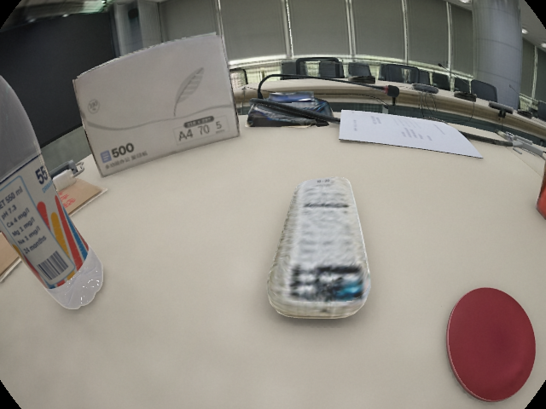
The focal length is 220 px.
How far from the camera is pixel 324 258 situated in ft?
0.448

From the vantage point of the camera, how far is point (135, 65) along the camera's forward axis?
0.962ft

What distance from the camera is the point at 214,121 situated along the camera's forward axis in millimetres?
417

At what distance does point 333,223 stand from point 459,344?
5.05 inches

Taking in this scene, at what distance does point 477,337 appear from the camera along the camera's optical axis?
3.24 inches

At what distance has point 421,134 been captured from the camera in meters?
0.363

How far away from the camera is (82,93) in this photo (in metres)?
0.277

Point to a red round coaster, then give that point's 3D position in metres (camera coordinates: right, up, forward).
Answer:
(482,319), at (0.144, -0.080, 0.090)

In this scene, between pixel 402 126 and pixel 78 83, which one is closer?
pixel 78 83

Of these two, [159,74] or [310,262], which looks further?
[159,74]

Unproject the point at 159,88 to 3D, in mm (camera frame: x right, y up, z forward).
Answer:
(-210, 214, 336)

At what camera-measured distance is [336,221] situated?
166 mm

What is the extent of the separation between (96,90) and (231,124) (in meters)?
0.290

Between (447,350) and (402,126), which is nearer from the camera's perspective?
(447,350)

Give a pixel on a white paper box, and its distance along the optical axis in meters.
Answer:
(164, 108), 0.362 meters

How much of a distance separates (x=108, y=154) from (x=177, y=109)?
17.3 centimetres

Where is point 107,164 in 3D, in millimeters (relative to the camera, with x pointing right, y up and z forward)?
(-345, 83, 374)

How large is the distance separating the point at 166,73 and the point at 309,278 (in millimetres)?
407

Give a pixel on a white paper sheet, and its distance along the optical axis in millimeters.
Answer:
(399,132), 373 millimeters

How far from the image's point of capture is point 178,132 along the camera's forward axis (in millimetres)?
400
